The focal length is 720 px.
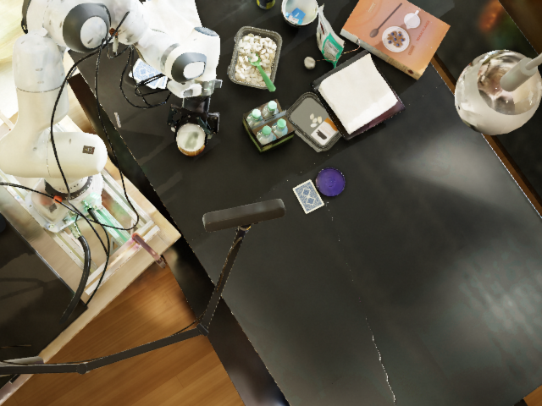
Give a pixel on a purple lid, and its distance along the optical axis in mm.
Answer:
(329,186), 2180 mm

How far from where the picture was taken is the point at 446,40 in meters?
2.611

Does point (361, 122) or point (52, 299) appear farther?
point (361, 122)

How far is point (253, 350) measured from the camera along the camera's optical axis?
237.1cm

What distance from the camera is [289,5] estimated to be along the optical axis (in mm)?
2255

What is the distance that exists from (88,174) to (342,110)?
81.1 cm

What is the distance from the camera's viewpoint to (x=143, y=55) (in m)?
1.913

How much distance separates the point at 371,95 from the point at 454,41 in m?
0.646

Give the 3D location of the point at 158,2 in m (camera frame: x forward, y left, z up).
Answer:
(2.235, 0.351, 0.626)

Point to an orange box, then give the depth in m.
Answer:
(380, 34), 2.239 m

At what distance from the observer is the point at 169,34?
7.303 feet

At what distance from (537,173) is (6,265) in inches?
70.53

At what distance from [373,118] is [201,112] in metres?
0.518

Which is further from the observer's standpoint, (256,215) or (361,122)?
(361,122)

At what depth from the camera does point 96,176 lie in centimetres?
199.4

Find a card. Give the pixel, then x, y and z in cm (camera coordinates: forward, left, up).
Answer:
(304, 195), at (217.3, -10.1, 2.2)

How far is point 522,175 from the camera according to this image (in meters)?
2.550

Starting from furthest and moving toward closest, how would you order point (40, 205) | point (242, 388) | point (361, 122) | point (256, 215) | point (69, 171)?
point (242, 388) → point (361, 122) → point (40, 205) → point (69, 171) → point (256, 215)

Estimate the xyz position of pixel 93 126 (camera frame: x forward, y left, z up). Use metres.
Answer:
(2.467, 0.613, 0.265)

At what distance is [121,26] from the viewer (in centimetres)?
163.7
